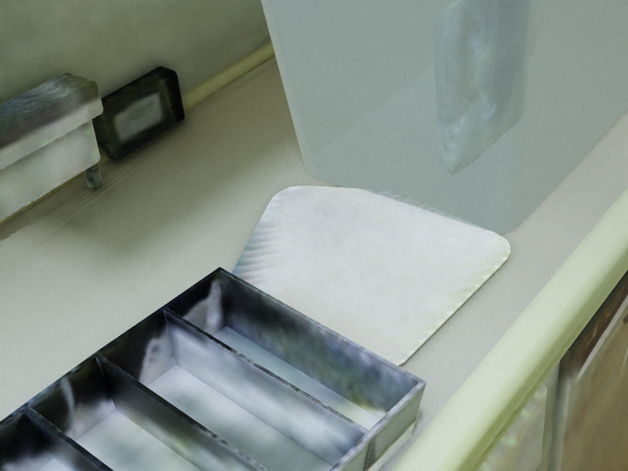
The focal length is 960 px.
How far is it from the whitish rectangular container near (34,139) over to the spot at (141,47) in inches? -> It's about 8.1 in.
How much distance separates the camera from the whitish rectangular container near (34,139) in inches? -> I'd say 33.7 in.
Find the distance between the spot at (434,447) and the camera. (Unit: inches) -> Estimated at 25.3 in.
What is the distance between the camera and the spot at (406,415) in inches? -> Its depth is about 25.2 in.
